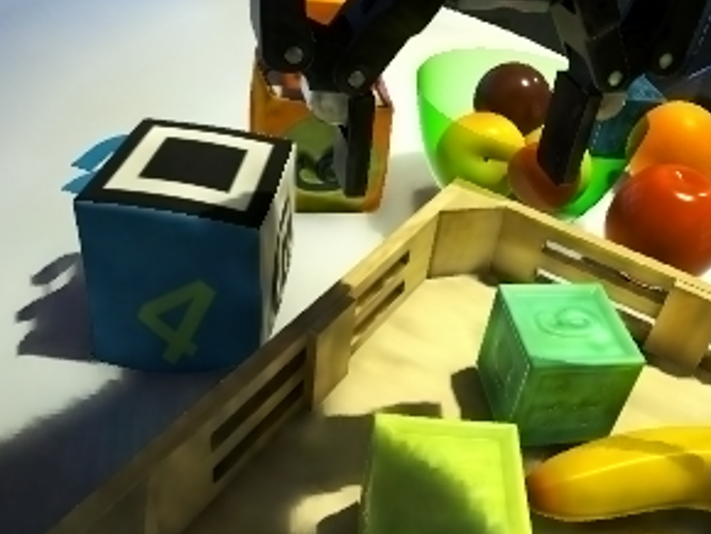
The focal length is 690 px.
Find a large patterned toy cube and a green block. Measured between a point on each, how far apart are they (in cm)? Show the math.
Large patterned toy cube: at (158, 287), depth ≈ 29.8 cm
Green block: at (567, 341), depth ≈ 30.0 cm
Gap across the image ≈ 18.0 cm
Depth gap = 30.0 − 29.8 = 0.2 cm
Straight-line distance = √(gap across the image² + depth gap²) = √(18.0² + 0.2²) = 18.0 cm
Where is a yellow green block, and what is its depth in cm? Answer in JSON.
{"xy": [454, 481], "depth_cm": 23.3}
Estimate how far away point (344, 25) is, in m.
0.209
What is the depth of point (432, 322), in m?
0.371
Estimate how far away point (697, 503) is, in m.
0.286
